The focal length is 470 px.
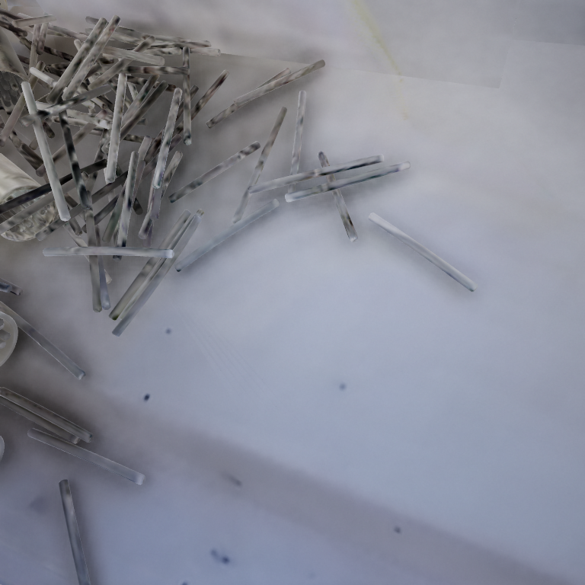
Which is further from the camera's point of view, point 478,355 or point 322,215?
point 322,215

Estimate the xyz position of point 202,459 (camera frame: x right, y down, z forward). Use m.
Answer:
(-0.024, 0.045, 0.127)

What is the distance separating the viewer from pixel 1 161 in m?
0.159

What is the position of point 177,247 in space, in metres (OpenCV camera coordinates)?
(-0.036, -0.014, 0.147)

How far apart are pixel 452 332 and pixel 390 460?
0.037 m

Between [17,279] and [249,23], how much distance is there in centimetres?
12.1

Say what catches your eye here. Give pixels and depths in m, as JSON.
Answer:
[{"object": "thin grey rod", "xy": [69, 507], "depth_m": 0.128}]

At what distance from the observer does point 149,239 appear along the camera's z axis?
0.153 metres

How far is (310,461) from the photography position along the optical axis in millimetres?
117

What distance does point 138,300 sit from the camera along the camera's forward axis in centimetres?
14.1

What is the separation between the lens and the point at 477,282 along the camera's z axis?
0.129 meters

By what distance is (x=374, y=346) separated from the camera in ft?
0.415

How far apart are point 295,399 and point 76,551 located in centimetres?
6.9

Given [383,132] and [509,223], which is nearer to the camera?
[509,223]

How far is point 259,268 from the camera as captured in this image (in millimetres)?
143

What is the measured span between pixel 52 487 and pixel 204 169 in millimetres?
109

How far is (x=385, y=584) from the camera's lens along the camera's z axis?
0.111 metres

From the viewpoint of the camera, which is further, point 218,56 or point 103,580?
point 218,56
